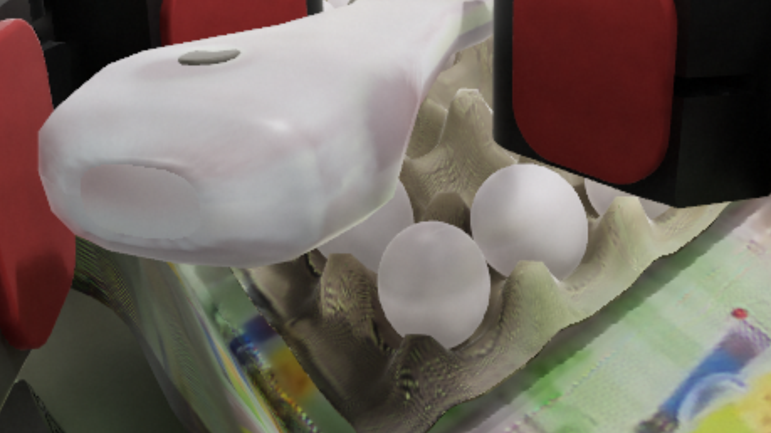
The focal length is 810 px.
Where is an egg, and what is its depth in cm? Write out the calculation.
Pixel: (422, 274)
Edges: (379, 268), (488, 296)
Size in pixels = sqrt((488 - 379)^2 + (296 - 268)^2) = 113 px
Actual size: about 3.9 cm
Depth = focal length * actual size / size in pixels = 810 * 3.9 / 113 = 28.0 cm
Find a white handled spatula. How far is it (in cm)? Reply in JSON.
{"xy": [225, 195], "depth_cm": 6.1}
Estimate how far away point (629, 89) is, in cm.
11.6
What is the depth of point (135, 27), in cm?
11.2
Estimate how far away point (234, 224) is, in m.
0.06
